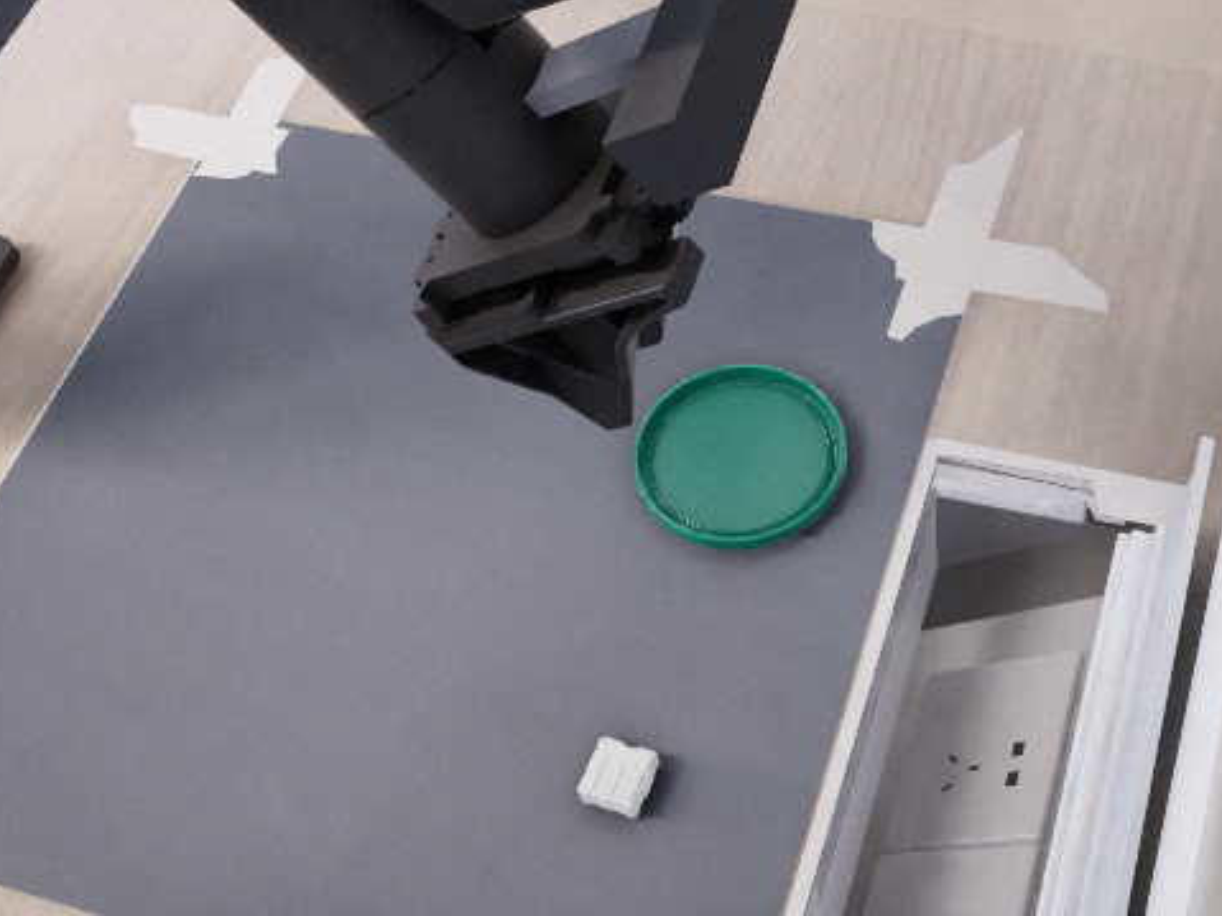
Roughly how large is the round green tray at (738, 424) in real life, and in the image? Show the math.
Physical size ≈ 9.2 cm
Edge pixels: (633, 458), (846, 458)
Size in the image = 846 - 633 = 213 px
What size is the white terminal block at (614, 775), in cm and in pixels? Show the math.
Physical size ≈ 2.5 cm
Edge pixels: (587, 766), (650, 787)
Size in the image = sqrt((650 - 587)^2 + (787 - 766)^2) = 66 px
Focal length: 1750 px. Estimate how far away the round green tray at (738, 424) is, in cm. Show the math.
Depth = focal length * physical size / size in the image = 1750 * 9.2 / 213 = 75.6 cm
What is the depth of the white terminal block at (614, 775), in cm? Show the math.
Depth = focal length * physical size / size in the image = 1750 * 2.5 / 66 = 66.3 cm
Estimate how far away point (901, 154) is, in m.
0.849
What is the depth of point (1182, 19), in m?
0.881
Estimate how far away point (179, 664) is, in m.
0.729
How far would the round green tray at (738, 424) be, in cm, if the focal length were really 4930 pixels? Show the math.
Depth = focal length * physical size / size in the image = 4930 * 9.2 / 213 = 212.9 cm
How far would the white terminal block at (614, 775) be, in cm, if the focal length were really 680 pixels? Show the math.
Depth = focal length * physical size / size in the image = 680 * 2.5 / 66 = 25.8 cm
